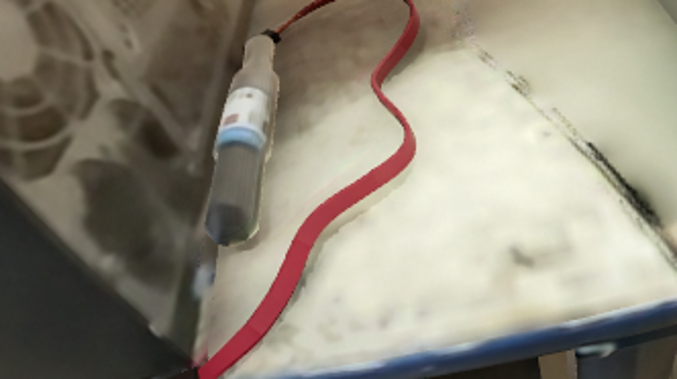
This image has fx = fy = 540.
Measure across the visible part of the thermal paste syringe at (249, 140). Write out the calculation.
Real size ≈ 2.3 cm
Edges: (216, 135), (271, 144)
Apparent size = √((271 - 216)² + (144 - 135)²) = 56 px
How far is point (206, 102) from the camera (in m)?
0.250
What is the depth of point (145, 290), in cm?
16.2
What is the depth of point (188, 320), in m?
0.180
